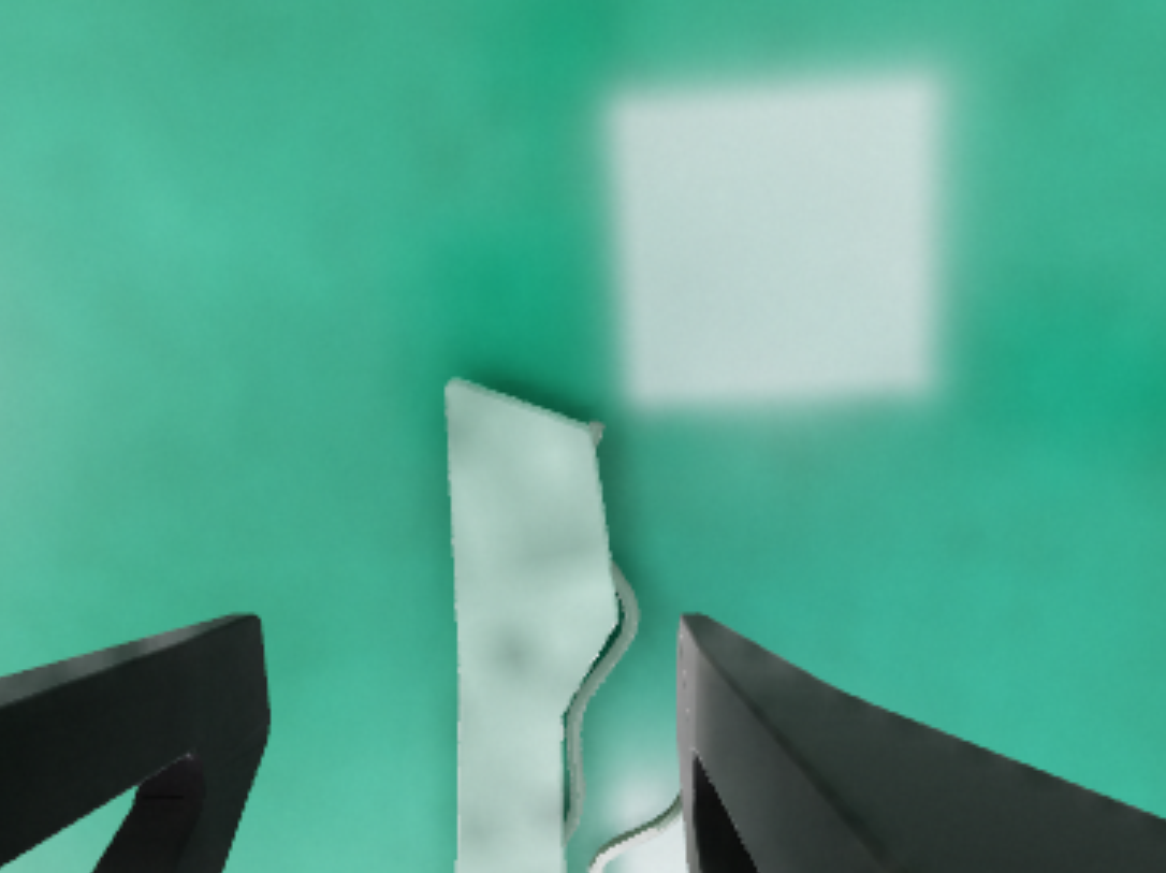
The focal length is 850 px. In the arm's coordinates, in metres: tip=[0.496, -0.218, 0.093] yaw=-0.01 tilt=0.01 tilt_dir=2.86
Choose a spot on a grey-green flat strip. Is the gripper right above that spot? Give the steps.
Grey-green flat strip: pixel (533, 471)
Going straight down, the gripper lands at: (517, 496)
Gap right in the picture: about 0.002 m
Gap up in the picture: about 0.004 m
Picture right, in the arm's axes = (cos(yaw), sin(yaw)) = (cos(-0.01), sin(-0.01)) = (1.000, -0.010)
Picture up, in the arm's axes = (-sin(yaw), cos(yaw)) = (0.010, 1.000)
Move = gap right * picture right + gap up * picture up = 0.002 * (1.000, -0.010) + 0.004 * (0.010, 1.000) = (0.002, 0.004) m
Goal = tip + move = (0.496, -0.218) + (0.002, 0.004) = (0.498, -0.214) m
Length of the move = sqrt(0.002^2 + 0.004^2) = 0.004 m
Lined up (within 0.02 m)? 0.004 < 0.02, so yes
